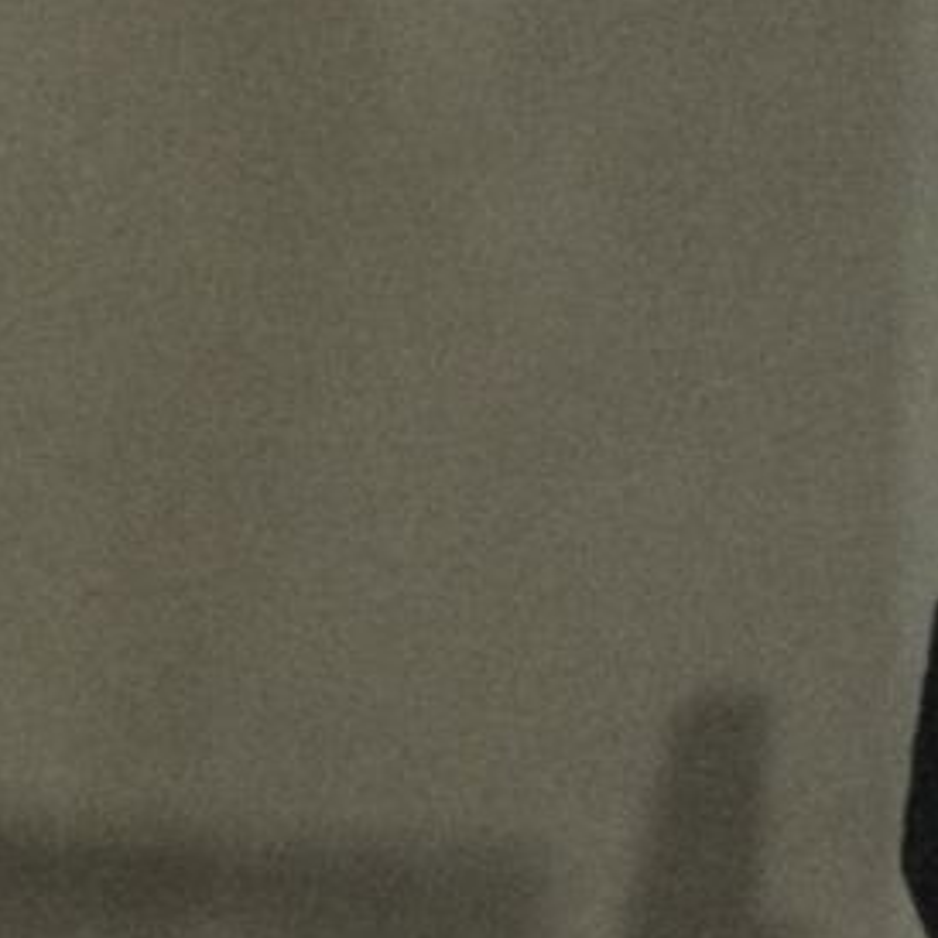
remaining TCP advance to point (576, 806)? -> 3.7 cm
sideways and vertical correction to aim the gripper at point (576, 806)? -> right by 2.1 cm, down by 4.5 cm
